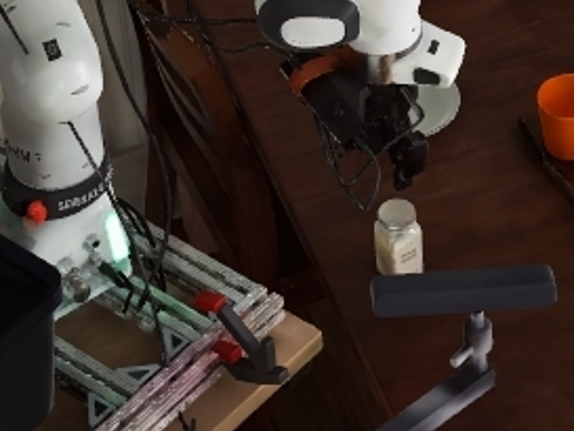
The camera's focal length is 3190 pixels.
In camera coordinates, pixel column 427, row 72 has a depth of 3.49 metres.
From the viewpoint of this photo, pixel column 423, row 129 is 3.91 metres away.
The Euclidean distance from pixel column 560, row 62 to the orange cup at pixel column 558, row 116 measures 0.20 metres.
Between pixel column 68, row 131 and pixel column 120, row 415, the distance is 0.32 metres.
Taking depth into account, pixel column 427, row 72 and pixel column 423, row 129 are 0.42 metres apart.
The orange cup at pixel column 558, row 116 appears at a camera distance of 3.80 metres.
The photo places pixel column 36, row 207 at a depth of 3.61 metres.
